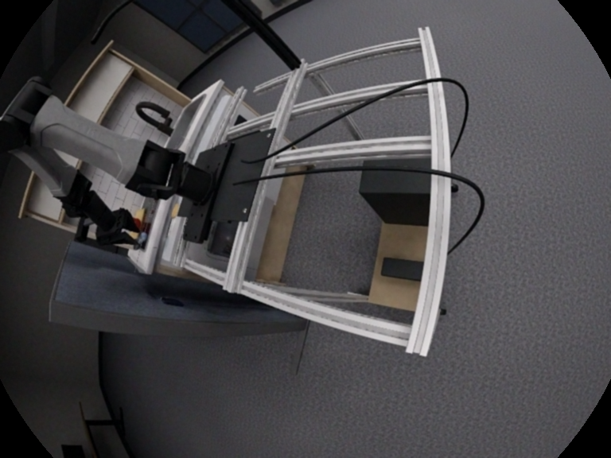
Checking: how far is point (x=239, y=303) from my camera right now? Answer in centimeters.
94.7

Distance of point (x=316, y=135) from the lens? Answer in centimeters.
122.3

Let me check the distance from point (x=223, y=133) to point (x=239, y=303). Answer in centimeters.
71.2

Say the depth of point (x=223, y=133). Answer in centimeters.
49.4

